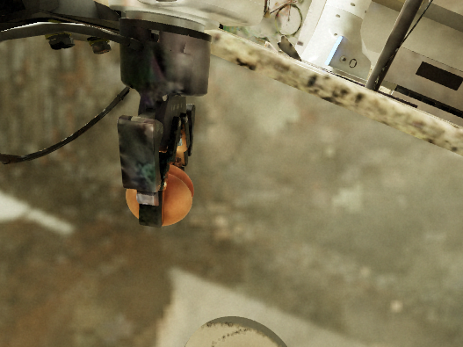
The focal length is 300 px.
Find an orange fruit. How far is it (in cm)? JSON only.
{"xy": [176, 203], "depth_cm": 29.3}
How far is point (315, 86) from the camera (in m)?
0.352
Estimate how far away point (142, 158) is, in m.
0.233
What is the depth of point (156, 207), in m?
0.281
